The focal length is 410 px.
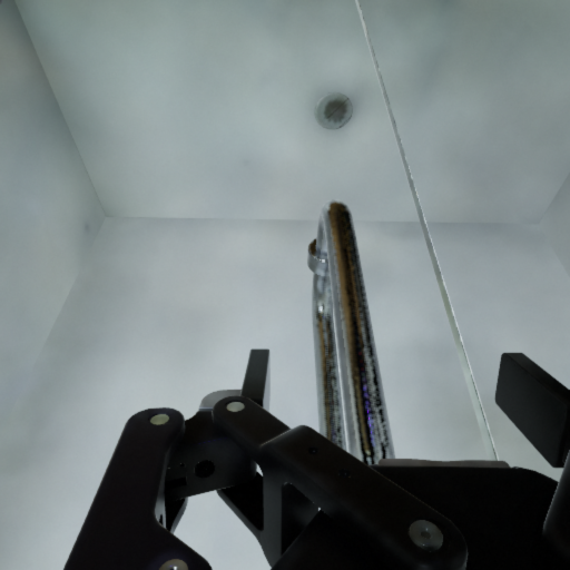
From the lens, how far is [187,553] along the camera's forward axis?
66 millimetres

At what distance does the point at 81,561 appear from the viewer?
65mm

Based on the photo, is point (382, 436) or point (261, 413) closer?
point (261, 413)

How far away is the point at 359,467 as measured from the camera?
8.1cm

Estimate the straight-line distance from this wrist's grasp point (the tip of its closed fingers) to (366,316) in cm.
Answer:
4.3

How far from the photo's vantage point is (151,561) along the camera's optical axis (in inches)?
2.56

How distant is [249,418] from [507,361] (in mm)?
99

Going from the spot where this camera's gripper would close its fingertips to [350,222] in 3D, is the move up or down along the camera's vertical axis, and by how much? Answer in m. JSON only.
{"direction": "up", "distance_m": 0.069}

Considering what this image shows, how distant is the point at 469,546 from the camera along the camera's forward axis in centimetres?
7.1

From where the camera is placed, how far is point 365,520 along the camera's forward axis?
0.07 metres

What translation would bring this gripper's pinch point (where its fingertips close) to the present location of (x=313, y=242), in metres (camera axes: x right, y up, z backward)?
(-0.014, 0.064, -0.160)

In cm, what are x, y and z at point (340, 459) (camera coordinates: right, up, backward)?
(1.1, -3.6, -8.3)

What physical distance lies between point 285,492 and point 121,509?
33 mm

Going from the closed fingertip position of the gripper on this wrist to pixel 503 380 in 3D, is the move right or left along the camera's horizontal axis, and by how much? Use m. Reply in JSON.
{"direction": "right", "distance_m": 0.043}

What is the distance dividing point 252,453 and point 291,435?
11 millimetres

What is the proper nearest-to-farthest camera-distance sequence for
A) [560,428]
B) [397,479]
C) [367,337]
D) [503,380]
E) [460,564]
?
[460,564]
[397,479]
[560,428]
[503,380]
[367,337]

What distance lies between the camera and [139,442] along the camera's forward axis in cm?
9.4

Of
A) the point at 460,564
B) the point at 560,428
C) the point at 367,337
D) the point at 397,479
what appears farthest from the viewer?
the point at 367,337

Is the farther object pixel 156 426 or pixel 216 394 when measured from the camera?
pixel 216 394

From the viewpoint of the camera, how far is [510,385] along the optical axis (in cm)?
14.5

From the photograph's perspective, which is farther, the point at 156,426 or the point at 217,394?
the point at 217,394

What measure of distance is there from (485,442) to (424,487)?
17.3 cm

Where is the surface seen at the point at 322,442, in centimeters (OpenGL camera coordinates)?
(0.8, -3.4, -8.9)

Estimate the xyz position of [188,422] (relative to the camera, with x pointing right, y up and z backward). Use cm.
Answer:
(-2.6, -3.8, -11.1)

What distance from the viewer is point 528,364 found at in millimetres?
140

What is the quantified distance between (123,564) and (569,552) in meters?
0.07
